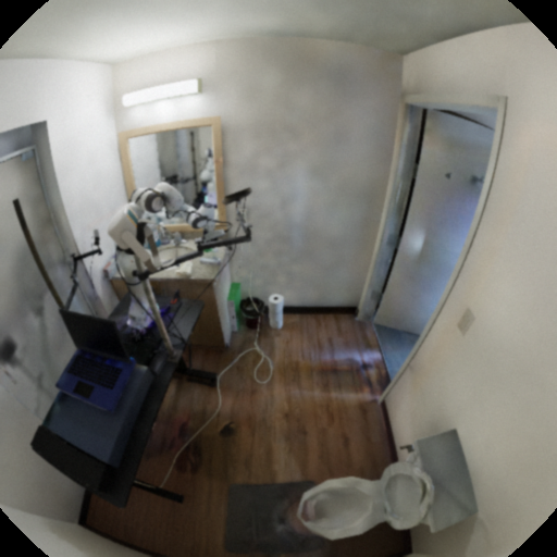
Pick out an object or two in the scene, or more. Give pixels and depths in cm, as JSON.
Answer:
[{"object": "laptop", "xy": [93, 381], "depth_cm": 80.7}, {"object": "toilet mat", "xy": [257, 505], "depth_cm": 109.6}, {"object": "trash bin", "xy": [248, 305], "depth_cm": 234.8}, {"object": "green box", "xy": [232, 299], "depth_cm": 208.5}]

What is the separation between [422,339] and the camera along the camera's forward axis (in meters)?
1.226

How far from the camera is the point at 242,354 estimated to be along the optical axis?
83.01 inches

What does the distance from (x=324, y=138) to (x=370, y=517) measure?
2313mm

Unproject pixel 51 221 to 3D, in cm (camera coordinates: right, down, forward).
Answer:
(-144.8, -36.5, 109.0)

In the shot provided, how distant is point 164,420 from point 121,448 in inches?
38.37

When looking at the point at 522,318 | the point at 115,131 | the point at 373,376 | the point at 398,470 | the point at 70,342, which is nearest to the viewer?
the point at 522,318

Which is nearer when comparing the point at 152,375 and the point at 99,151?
the point at 152,375

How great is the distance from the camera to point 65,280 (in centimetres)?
127.0

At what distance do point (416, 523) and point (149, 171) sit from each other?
8.785 ft

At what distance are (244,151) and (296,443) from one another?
2100mm

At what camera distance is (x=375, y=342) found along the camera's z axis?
7.324 feet

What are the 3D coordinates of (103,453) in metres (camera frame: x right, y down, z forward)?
(-0.663, 0.663, 0.612)

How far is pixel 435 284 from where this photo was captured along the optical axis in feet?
6.212

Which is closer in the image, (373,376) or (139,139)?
(139,139)

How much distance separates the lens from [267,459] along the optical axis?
137.6cm

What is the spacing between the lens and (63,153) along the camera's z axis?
95.9cm

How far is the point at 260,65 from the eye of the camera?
4.034ft
